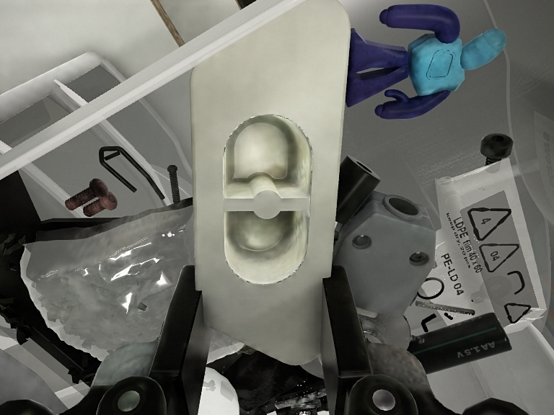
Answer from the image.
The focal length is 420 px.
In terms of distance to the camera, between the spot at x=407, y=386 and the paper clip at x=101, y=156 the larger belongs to the paper clip at x=101, y=156.
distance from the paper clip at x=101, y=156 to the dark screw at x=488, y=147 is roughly 0.112 meters
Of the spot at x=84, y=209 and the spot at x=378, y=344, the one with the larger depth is the spot at x=84, y=209.
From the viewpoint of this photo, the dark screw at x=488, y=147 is 0.118 meters away.
